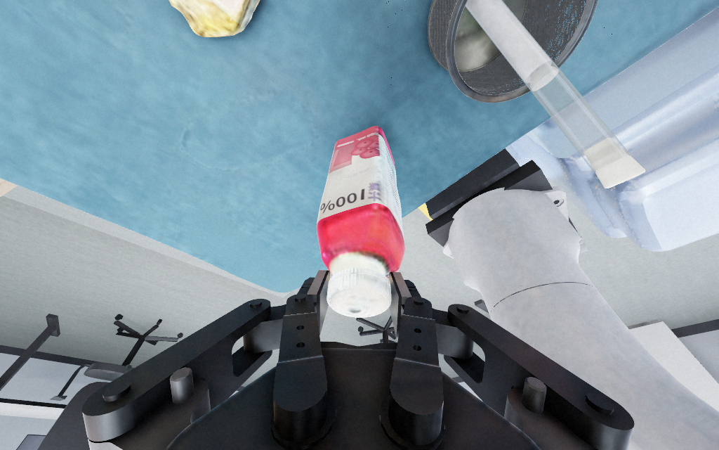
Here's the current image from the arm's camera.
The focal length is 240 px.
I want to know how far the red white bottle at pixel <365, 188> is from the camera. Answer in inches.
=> About 7 in.
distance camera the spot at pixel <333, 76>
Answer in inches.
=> About 10 in.
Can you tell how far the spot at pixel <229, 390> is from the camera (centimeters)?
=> About 9 cm.
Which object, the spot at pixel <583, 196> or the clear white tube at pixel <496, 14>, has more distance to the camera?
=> The spot at pixel <583, 196>.
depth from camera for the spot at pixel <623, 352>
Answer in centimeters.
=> About 19 cm.
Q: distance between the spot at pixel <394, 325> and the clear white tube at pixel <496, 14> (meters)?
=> About 0.23 m.
